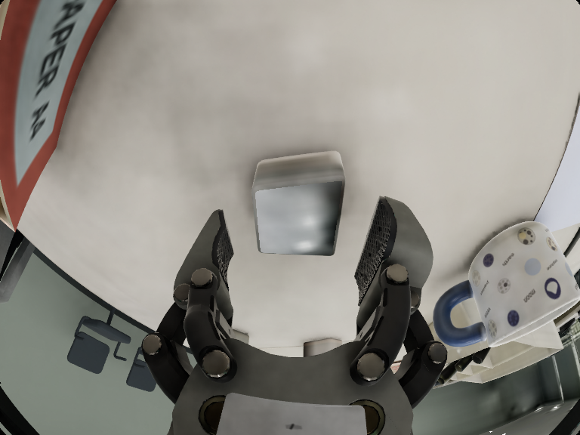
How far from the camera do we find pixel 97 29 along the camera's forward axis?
2.51 inches

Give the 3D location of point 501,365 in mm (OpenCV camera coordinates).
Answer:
(376, 264, 268)

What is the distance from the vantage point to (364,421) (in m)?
0.049

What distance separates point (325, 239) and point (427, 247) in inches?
2.38

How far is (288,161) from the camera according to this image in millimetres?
117

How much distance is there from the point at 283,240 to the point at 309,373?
8.0cm

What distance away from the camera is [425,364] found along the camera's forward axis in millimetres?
66

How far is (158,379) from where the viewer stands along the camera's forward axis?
0.061 metres

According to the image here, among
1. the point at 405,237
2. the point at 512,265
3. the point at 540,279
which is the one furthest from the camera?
the point at 512,265

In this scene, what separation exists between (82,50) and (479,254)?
299mm

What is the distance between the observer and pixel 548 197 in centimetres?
12.6

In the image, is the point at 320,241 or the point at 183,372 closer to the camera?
the point at 183,372

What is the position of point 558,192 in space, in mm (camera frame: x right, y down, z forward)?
(229, -22, 121)

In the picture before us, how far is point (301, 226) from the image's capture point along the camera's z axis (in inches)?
4.91

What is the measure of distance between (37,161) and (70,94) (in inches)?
1.63

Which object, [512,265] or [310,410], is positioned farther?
[512,265]

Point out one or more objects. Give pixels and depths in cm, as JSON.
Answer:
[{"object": "small rounded block", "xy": [282, 208], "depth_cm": 11.6}, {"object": "white mug", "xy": [536, 285], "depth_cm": 10.9}]

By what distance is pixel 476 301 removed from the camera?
0.553 ft
